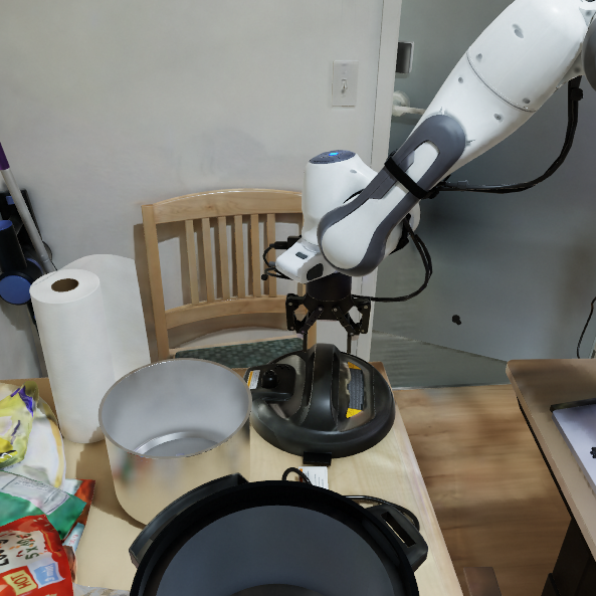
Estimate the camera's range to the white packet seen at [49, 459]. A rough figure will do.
1.0 meters.
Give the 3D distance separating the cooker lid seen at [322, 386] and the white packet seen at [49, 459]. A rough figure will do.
Around 0.5 meters, point to point.
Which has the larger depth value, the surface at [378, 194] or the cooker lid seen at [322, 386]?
That would be the cooker lid seen at [322, 386].
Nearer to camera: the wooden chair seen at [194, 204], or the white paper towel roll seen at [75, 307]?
The white paper towel roll is in front.
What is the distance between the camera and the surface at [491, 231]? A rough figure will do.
I'd say 2.3 meters.
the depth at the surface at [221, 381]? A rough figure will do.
Maybe 1.0 meters.
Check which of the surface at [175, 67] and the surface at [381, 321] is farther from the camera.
I think the surface at [381, 321].
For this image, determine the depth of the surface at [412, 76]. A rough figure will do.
Roughly 2.2 meters from the viewpoint.
